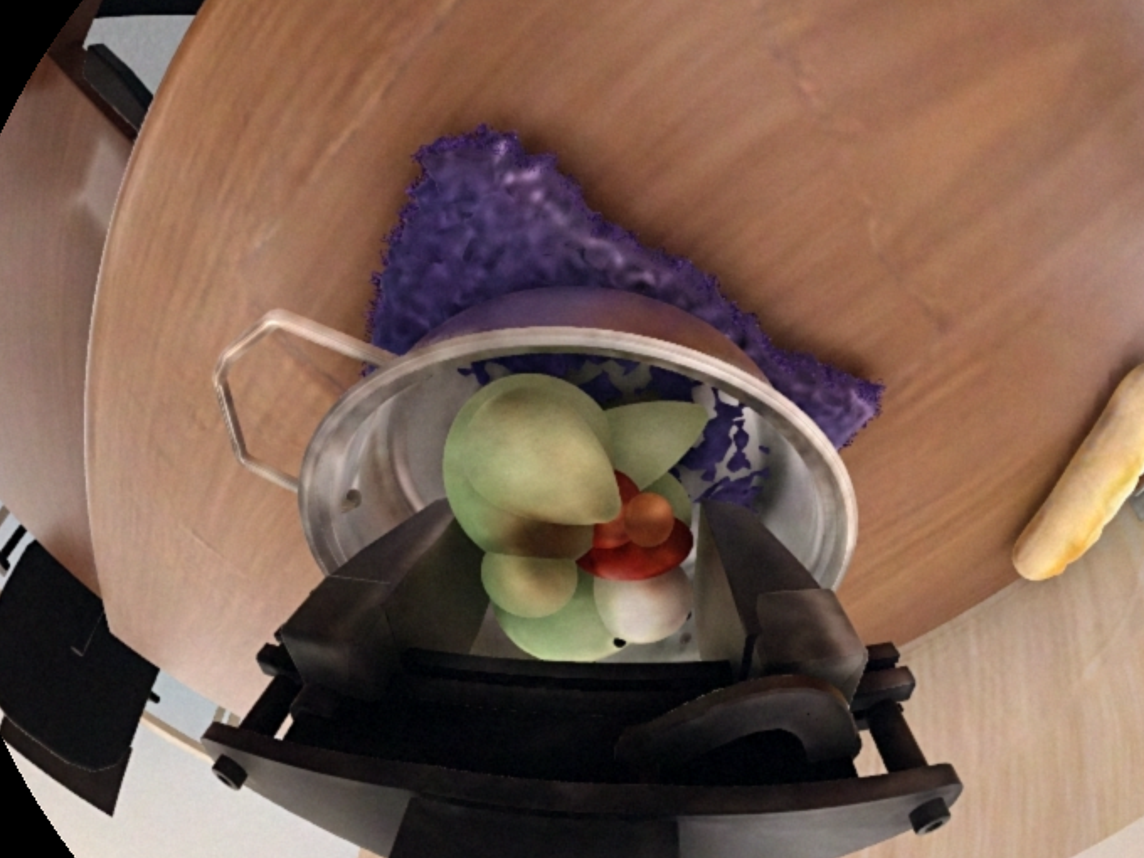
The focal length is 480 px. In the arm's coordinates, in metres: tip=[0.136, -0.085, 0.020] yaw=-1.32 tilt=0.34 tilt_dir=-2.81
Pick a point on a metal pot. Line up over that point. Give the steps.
Metal pot: at (392, 439)
Spot straight below the gripper: (587, 521)
Error right in the image ≈ -0.043 m
Error up in the image ≈ 0.018 m
Image right, in the arm's axes = (cos(yaw), sin(yaw)) = (cos(-1.32), sin(-1.32)) = (0.248, -0.969)
Image up, in the arm's axes = (-sin(yaw), cos(yaw)) = (0.969, 0.248)
Move = error right × image right + error up × image up = -0.043 × (0.248, -0.969) + 0.018 × (0.969, 0.248) = (0.007, 0.046) m
Target = tip + move = (0.136, -0.085) + (0.007, 0.046) = (0.143, -0.039) m
Length of the move = √(0.007² + 0.046²) = 0.047 m
Already lined up (within 0.02 m)? 0.047 ≥ 0.02, so no
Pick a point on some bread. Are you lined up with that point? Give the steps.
Bread: at (1124, 438)
Spot straight below the gripper: (587, 521)
Error right in the image ≈ 0.171 m
Error up in the image ≈ 0.016 m
Image right, in the arm's axes = (cos(yaw), sin(yaw)) = (cos(-1.32), sin(-1.32)) = (0.248, -0.969)
Image up, in the arm's axes = (-sin(yaw), cos(yaw)) = (0.969, 0.248)
Move = error right × image right + error up × image up = 0.171 × (0.248, -0.969) + 0.016 × (0.969, 0.248) = (0.058, -0.162) m
Target = tip + move = (0.136, -0.085) + (0.058, -0.162) = (0.194, -0.247) m
Length of the move = √(0.058² + (-0.162)²) = 0.172 m
Lined up (within 0.02 m)? 0.172 ≥ 0.02, so no
